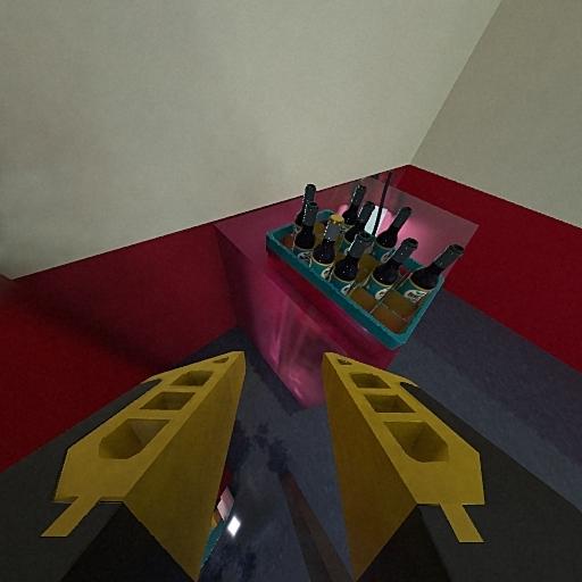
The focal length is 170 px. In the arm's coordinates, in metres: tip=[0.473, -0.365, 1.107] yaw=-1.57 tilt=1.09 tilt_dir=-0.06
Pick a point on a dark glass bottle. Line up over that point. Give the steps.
Dark glass bottle: pixel (321, 265)
Spot straight below the gripper: (264, 419)
Offset right in the image ≈ 0.089 m
Offset up in the image ≈ 0.254 m
Image right, in the arm's axes = (cos(yaw), sin(yaw)) = (cos(-1.57), sin(-1.57)) = (0.001, -1.000)
Image up, in the arm's axes = (-sin(yaw), cos(yaw)) = (1.000, 0.001)
Move = offset right × image right + offset up × image up = 0.089 × (0.001, -1.000) + 0.254 × (1.000, 0.001) = (0.254, -0.089) m
Target = tip + move = (0.473, -0.365) + (0.254, -0.089) = (0.727, -0.454) m
Distance to move = √(0.254² + (-0.089)²) = 0.269 m
Lined up already (within 0.02 m)? 0.269 ≥ 0.02, so no
